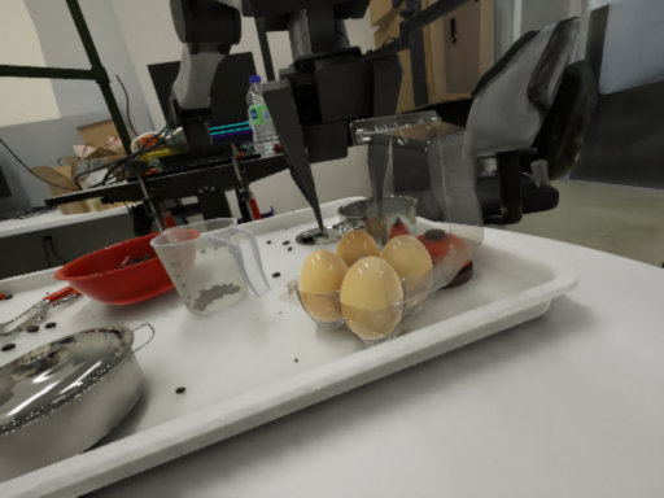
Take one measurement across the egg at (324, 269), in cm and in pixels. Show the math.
True span ≈ 3.3 cm
Edges: (324, 250), (324, 292)
Span in pixels = 292 - 250 = 42 px
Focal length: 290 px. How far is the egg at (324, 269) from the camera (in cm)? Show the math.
Distance from the camera = focal length * true span / span in pixels = 290 * 3.3 / 42 = 22.8 cm
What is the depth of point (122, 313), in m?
0.343
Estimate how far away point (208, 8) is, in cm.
44.7
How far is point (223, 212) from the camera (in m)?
0.780
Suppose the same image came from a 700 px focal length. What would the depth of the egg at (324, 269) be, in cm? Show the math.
Distance from the camera = focal length * true span / span in pixels = 700 * 3.3 / 42 = 55.0 cm
